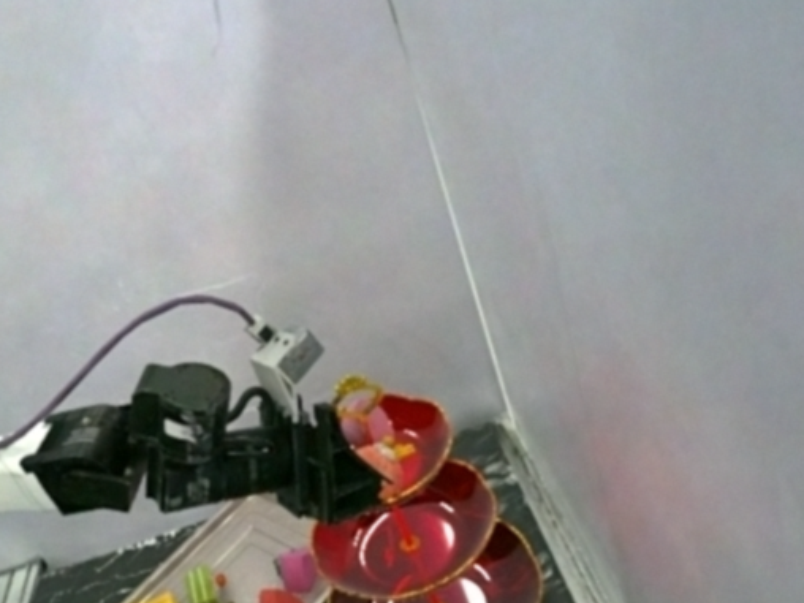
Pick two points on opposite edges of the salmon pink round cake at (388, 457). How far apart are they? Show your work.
True size ≈ 4.1 cm
Edge pixels: (381, 442), (401, 483)
Size in the image = √((401 - 381)² + (483 - 442)²) = 46 px
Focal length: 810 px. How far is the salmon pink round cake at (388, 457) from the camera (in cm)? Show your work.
Depth = focal length × true size / size in the image = 810 × 4.1 / 46 = 72.2 cm
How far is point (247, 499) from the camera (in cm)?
117.8
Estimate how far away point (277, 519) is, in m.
1.120
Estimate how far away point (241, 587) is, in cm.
103.9
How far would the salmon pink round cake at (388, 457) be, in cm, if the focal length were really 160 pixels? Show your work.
Depth = focal length × true size / size in the image = 160 × 4.1 / 46 = 14.3 cm
